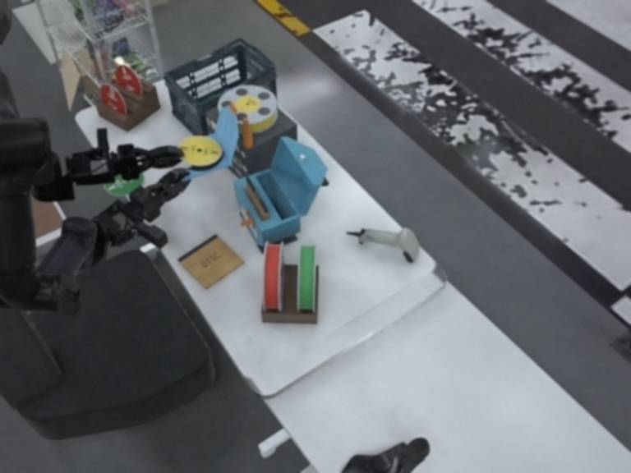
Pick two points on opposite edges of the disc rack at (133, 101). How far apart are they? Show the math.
Real span ≈ 15.9 cm
Edge pixels: (113, 82), (142, 121)
Span in the image = √((142 - 113)² + (121 - 82)²) = 49 px
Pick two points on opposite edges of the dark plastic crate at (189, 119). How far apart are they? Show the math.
Real span ≈ 37.4 cm
Edge pixels: (171, 110), (274, 63)
Span in the image = √((274 - 171)² + (110 - 63)²) = 113 px
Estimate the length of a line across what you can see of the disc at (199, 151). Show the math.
Real span ≈ 10.2 cm
Edge pixels: (183, 151), (221, 151)
Span in the image = 221 - 183 = 38 px
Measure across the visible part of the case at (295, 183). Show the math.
Real span ≈ 28.1 cm
Edge pixels: (247, 227), (321, 160)
Span in the image = √((321 - 247)² + (227 - 160)²) = 100 px
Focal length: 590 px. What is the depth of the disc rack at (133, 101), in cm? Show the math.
Distance = focal length × real span / span in the image = 590 × 15.9 / 49 = 191.4 cm
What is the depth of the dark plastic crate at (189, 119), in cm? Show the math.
Distance = focal length × real span / span in the image = 590 × 37.4 / 113 = 195.3 cm
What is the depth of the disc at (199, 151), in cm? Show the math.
Distance = focal length × real span / span in the image = 590 × 10.2 / 38 = 158.4 cm
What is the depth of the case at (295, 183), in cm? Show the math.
Distance = focal length × real span / span in the image = 590 × 28.1 / 100 = 165.8 cm
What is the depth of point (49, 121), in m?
3.043
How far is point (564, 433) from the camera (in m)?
1.368
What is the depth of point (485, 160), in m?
2.923
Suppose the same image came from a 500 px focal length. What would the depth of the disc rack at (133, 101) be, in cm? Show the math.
Distance = focal length × real span / span in the image = 500 × 15.9 / 49 = 162.2 cm
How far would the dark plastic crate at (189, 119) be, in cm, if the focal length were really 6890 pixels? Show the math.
Distance = focal length × real span / span in the image = 6890 × 37.4 / 113 = 2280.4 cm
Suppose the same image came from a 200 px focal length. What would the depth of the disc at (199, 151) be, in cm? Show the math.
Distance = focal length × real span / span in the image = 200 × 10.2 / 38 = 53.7 cm
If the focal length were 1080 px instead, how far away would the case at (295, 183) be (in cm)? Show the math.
Distance = focal length × real span / span in the image = 1080 × 28.1 / 100 = 303.5 cm
